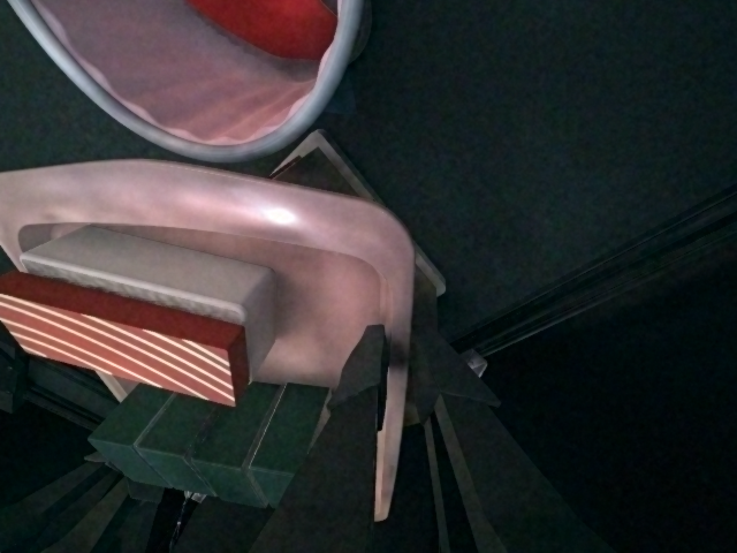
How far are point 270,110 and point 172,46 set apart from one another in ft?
0.147

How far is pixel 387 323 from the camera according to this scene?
0.101 meters

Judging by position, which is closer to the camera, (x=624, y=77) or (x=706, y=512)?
(x=706, y=512)

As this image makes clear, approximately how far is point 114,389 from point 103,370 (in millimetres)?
79

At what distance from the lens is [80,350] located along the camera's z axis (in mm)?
90

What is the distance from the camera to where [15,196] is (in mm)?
92

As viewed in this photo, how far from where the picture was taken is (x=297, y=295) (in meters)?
0.107

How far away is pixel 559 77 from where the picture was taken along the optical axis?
0.509 ft

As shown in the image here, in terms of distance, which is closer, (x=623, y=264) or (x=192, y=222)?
(x=192, y=222)

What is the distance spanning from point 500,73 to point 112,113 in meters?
0.173

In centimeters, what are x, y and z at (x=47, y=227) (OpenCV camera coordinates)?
(-11.4, -1.7, 10.6)

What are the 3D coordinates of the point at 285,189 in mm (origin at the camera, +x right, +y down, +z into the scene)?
(-21, -22, 75)

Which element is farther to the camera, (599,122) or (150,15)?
(599,122)

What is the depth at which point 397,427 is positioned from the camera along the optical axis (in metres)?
0.125

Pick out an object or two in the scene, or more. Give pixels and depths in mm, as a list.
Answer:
- green sushi slice (174, 456): 111 mm
- white block (253, 283): 92 mm
- dark green block (142, 417): 124 mm

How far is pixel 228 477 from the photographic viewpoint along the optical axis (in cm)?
11.5

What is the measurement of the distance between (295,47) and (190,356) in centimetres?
15.1

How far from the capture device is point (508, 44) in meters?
0.151
